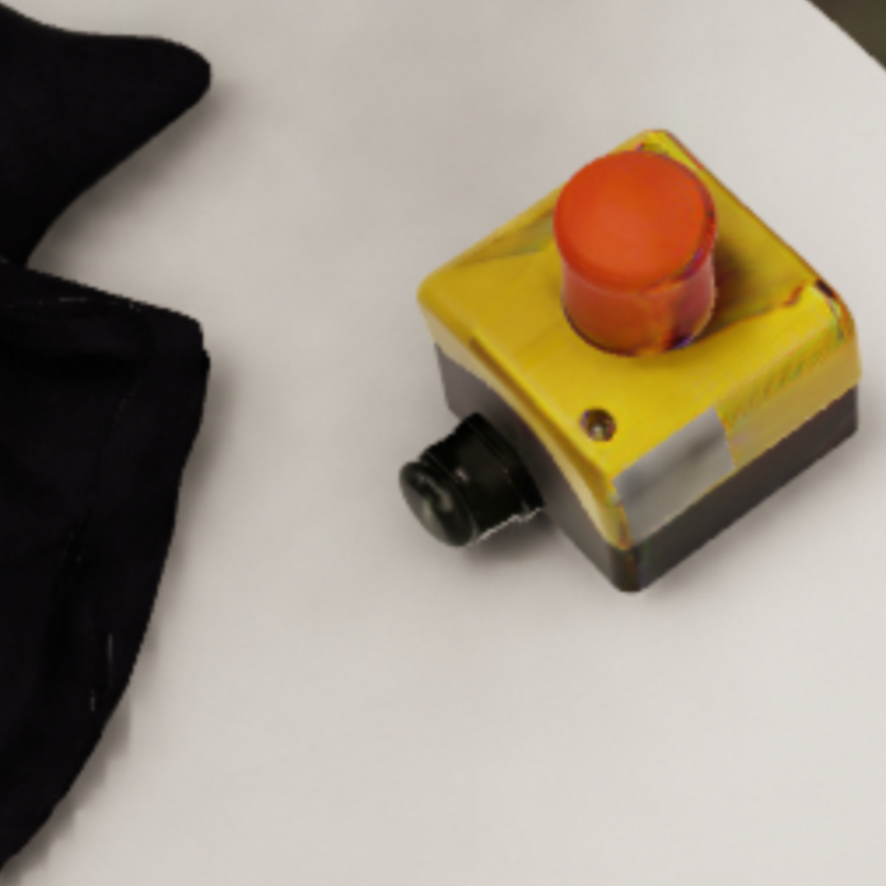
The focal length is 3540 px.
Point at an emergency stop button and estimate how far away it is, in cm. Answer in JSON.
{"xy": [628, 278], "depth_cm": 80.0}
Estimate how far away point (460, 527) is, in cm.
84.8
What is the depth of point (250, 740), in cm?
83.9
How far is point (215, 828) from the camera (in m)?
0.826
